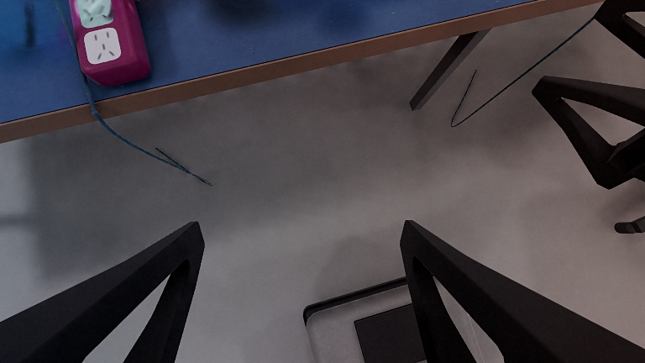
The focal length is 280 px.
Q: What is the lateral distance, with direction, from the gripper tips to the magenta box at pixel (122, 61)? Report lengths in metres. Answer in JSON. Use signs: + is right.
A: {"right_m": -0.194}
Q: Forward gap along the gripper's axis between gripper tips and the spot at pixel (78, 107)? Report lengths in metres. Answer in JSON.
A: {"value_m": 0.236}
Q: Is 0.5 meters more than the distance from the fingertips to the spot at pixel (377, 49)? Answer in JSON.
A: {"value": true}
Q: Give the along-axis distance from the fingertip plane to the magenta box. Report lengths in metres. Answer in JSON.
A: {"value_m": 0.237}
